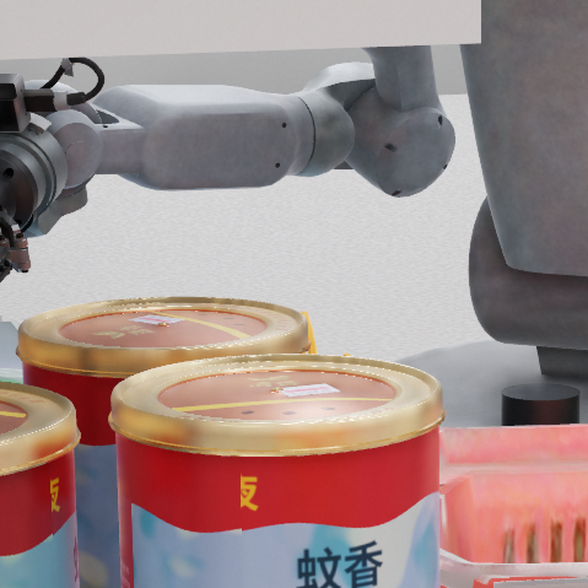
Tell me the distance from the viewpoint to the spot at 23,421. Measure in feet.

3.1ft

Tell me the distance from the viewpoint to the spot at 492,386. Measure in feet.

6.4ft

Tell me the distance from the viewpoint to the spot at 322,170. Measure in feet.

6.9ft

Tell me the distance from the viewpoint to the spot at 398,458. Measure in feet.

3.1ft

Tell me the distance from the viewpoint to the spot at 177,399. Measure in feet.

3.2ft

